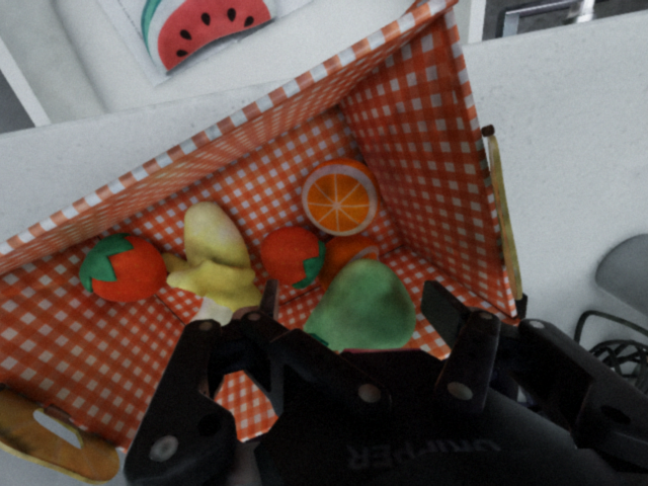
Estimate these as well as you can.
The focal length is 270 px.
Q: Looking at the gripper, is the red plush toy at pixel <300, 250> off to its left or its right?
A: Left
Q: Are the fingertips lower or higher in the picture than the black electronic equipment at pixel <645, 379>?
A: Higher
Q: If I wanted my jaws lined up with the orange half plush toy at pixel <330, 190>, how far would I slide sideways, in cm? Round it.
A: Left 1 cm
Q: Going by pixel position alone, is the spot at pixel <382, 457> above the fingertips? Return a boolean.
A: False
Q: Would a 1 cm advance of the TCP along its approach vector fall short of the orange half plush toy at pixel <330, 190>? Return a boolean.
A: True
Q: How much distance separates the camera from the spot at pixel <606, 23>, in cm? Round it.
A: 19 cm
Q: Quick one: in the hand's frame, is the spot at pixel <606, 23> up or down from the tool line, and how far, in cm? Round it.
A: Up 17 cm
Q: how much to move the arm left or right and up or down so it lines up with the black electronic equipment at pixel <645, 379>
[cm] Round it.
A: Right 35 cm / down 16 cm
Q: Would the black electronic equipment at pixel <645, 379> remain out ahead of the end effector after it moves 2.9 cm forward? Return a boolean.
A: True
